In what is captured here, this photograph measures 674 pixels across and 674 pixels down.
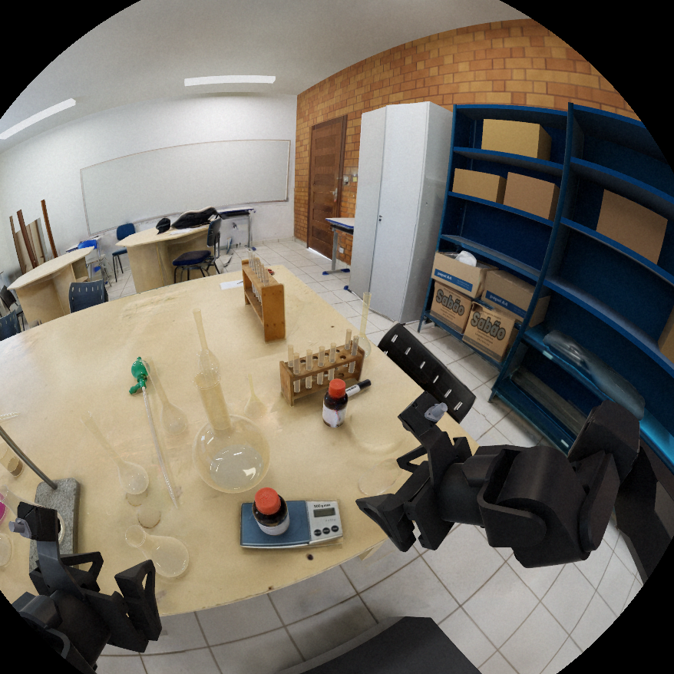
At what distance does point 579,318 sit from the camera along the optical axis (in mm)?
1317

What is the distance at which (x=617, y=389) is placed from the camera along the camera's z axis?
922 millimetres

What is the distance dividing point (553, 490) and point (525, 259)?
202.7cm

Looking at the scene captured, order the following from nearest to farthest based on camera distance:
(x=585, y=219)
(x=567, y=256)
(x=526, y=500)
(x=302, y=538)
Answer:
(x=526, y=500) < (x=302, y=538) < (x=585, y=219) < (x=567, y=256)

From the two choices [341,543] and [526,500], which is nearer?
[526,500]

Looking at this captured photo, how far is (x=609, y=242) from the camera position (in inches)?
31.95

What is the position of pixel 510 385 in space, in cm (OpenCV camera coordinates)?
(123.5, 32.2, 165.0)

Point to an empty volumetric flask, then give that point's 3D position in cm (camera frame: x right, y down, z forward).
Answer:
[129,479], at (-33.4, 22.6, 30.7)

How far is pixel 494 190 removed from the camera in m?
1.437

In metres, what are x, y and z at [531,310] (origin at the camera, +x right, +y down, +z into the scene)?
(1.140, -0.172, 1.324)

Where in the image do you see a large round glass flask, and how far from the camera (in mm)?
[239, 443], 343 mm

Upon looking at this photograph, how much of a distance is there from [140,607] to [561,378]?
2262 mm

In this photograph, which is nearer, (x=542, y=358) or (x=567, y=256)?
(x=567, y=256)

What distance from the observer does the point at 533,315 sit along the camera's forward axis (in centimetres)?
142.8

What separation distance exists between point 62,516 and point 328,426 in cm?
55.9

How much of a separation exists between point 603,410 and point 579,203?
1.753m

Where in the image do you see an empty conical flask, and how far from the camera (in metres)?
(170, 562), 0.221 metres

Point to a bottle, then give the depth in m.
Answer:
(281, 525), 0.292 m

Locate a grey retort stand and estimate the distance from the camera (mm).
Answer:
(58,494), 249 mm

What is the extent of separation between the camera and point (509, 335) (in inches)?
63.17

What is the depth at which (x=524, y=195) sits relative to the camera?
126.5 cm

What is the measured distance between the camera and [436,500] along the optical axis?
0.196 meters
